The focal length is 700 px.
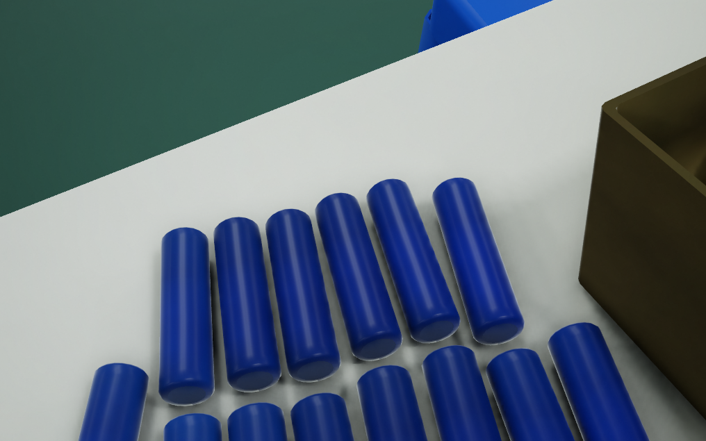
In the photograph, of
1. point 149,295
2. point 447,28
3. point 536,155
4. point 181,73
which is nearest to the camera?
point 149,295

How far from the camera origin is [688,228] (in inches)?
7.89

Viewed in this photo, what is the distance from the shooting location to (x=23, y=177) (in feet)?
4.34

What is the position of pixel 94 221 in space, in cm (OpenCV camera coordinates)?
(-11.2, 0.0, 30.3)

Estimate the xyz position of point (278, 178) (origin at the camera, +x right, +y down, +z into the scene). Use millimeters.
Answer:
(-33, -19, 312)

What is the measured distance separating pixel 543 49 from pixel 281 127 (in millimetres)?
140

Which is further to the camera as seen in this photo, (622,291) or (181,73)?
(181,73)

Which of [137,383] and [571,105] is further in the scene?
[571,105]

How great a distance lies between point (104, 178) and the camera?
0.32 meters

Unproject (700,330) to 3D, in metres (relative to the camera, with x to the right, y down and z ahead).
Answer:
(0.106, 0.033, 0.214)

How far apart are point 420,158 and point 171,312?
13.0 cm

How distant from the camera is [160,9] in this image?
5.414 feet

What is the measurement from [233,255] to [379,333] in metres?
0.06

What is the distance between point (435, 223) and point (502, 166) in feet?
0.15

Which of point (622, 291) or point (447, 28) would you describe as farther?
point (447, 28)

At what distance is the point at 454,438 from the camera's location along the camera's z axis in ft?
0.70

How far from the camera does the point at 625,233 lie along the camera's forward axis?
0.23 m

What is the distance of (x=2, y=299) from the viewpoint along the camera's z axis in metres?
0.28

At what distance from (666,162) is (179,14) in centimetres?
158.5

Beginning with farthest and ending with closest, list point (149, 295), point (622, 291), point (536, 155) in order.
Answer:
point (536, 155), point (149, 295), point (622, 291)

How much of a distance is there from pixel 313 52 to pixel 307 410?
4.443 feet

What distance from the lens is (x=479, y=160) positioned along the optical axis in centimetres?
31.1

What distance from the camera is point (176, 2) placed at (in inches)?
65.53
